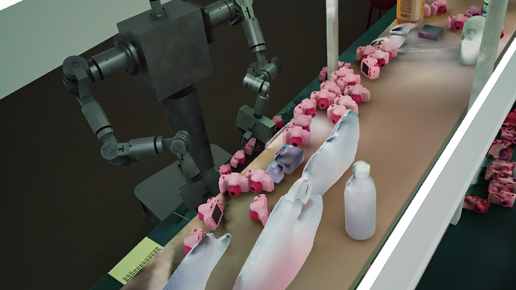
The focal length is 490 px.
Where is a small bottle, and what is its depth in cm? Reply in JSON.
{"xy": [365, 214], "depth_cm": 105.0}
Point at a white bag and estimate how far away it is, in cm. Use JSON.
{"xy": [292, 230], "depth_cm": 96.9}
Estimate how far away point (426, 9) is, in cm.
191.2
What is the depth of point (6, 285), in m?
2.683
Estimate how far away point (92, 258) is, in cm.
275.9
